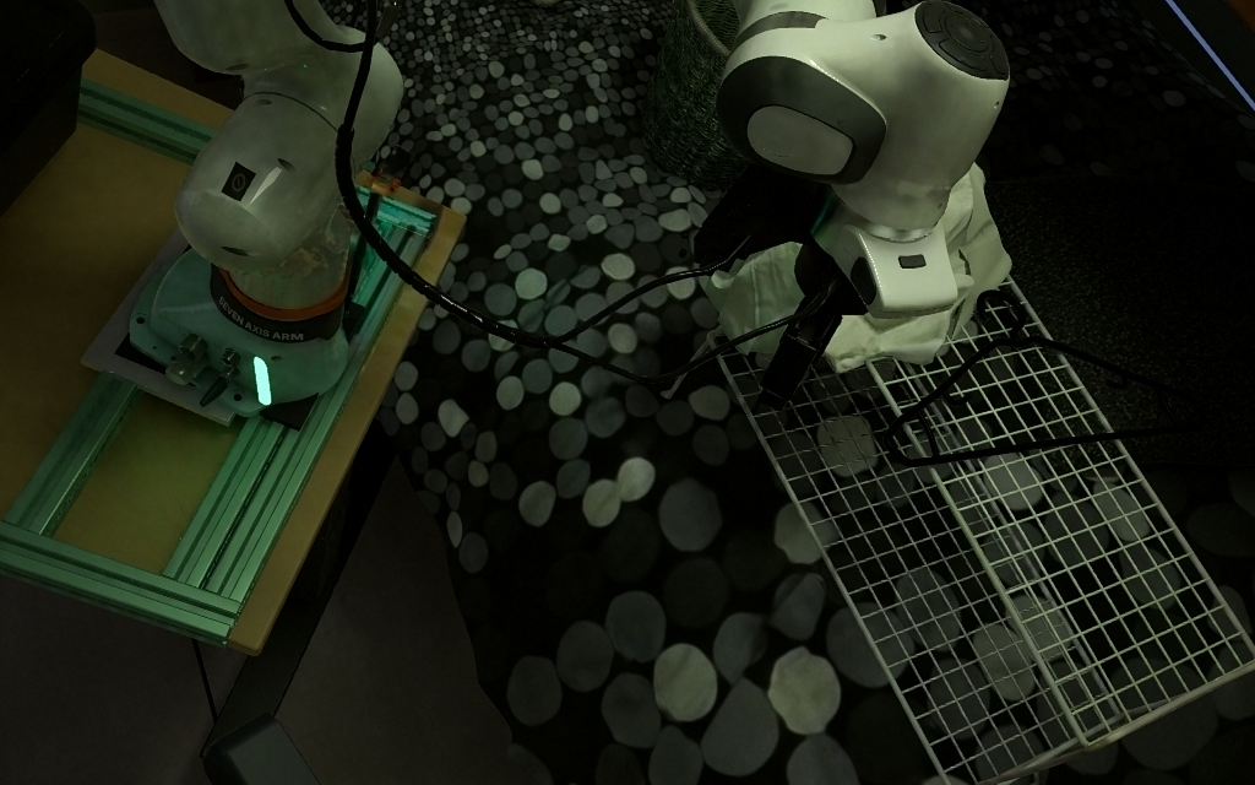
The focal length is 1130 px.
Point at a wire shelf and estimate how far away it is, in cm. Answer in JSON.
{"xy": [1124, 730], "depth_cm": 91.5}
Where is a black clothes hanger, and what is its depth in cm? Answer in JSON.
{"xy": [890, 432], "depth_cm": 100.3}
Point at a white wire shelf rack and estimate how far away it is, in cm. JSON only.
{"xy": [784, 481], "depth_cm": 119.5}
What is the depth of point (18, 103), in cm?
108.9
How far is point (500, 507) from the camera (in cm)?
140.2
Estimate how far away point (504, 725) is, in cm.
193.2
